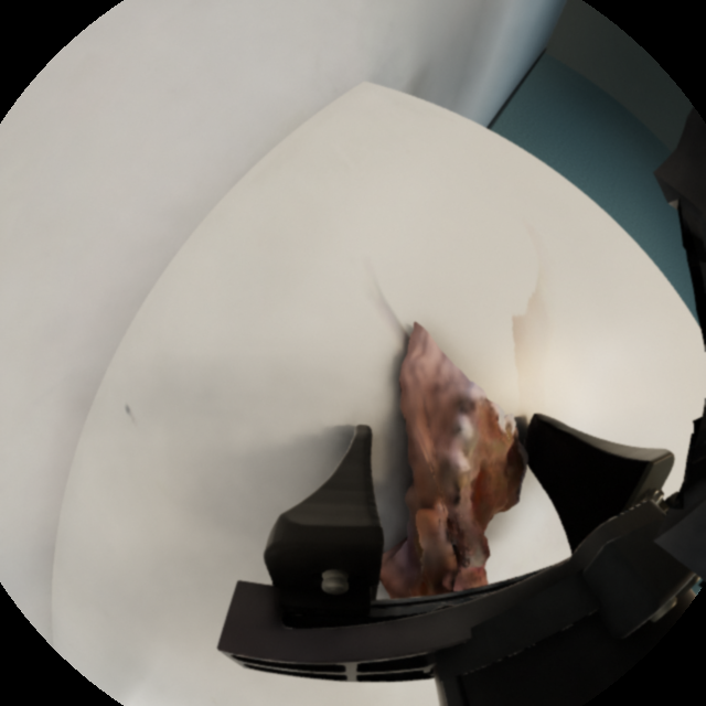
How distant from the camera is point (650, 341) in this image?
5.07 inches

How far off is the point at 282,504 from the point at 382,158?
19.7 centimetres

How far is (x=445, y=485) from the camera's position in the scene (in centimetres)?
9.4

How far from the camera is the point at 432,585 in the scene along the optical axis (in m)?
0.07

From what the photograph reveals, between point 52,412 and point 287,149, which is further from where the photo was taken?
point 287,149

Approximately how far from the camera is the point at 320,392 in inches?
4.95

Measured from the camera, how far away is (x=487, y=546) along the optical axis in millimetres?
84

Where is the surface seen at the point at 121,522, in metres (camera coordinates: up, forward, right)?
(-0.101, 0.112, -0.137)

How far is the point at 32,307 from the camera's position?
2.61 inches

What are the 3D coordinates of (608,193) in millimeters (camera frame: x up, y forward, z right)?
(934, 1041, 1497)

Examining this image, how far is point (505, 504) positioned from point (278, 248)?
6.34 inches

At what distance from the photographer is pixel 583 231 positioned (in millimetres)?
142

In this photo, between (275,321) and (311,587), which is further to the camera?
(275,321)

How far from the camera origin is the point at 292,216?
0.14 meters

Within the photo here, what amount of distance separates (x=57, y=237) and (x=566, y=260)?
0.26 m

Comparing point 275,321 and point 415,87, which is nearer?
point 275,321

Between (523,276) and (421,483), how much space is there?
118mm
